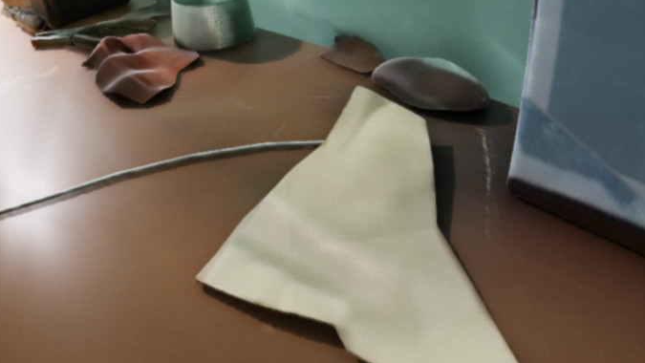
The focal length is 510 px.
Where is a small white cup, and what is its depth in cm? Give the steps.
Position in the image: (204, 9)
Endpoints: (172, 23), (252, 10)
Span in pixels = √((252 - 172)² + (23 - 10)²) = 81 px
True span ≈ 5.8 cm
Depth = focal length × true span / span in pixels = 510 × 5.8 / 81 = 36.5 cm
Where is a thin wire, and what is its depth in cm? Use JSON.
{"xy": [314, 143], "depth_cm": 23.3}
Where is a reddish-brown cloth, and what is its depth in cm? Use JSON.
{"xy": [145, 78], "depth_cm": 30.3}
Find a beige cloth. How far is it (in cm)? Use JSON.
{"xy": [340, 211], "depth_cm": 18.9}
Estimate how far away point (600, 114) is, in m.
0.15
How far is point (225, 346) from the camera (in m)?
0.14
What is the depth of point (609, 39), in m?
0.14
